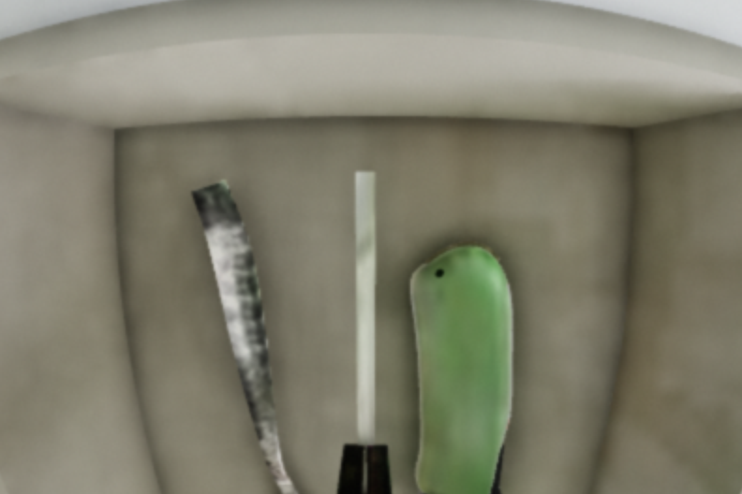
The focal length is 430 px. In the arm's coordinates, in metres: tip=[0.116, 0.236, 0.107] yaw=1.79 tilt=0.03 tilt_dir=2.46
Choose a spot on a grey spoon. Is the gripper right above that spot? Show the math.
Grey spoon: at (231, 270)
Where the gripper would land: (364, 395)
Gap right in the image ≈ -0.047 m
Gap up in the image ≈ 0.062 m
Image right, in the arm's axes = (cos(yaw), sin(yaw)) = (cos(1.79), sin(1.79)) = (-0.217, 0.976)
Image up, in the arm's axes = (-sin(yaw), cos(yaw)) = (-0.976, -0.217)
Move = gap right × image right + gap up × image up = -0.047 × (-0.217, 0.976) + 0.062 × (-0.976, -0.217) = (-0.050, -0.059) m
New position = tip + move = (0.116, 0.236) + (-0.050, -0.059) = (0.066, 0.177) m
Length of the move = √((-0.050)² + (-0.059)²) = 0.077 m
Lined up (within 0.02 m)? 0.077 ≥ 0.02, so no
